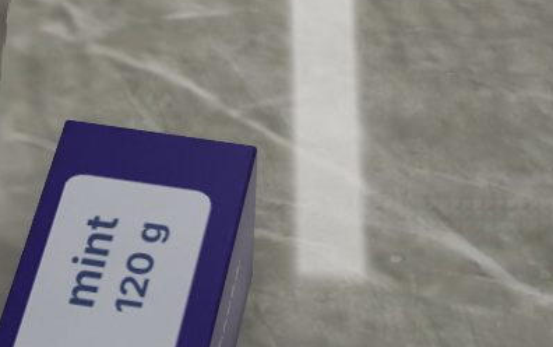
Q: How far from the camera would you say the surface at 205,62 is in mm?
A: 564 mm
Q: Tell me which of the surface at 32,51 and the surface at 48,328 sits nearer to the lens.
A: The surface at 48,328
Q: What distance separates the surface at 204,126 from the camera in mm?
A: 548 mm
Q: what depth is the surface at 402,300 at
I need it in mm.
A: 511 mm
Q: How far is the surface at 243,165 from where the picture was taken in mm?
A: 479 mm
Q: Tell me how far into the scene the surface at 330,295 sits, measured from the camera. I need it in mm.
A: 511 mm
Q: Between the surface at 204,126 and the surface at 48,328, how far is it in mm?
A: 114 mm
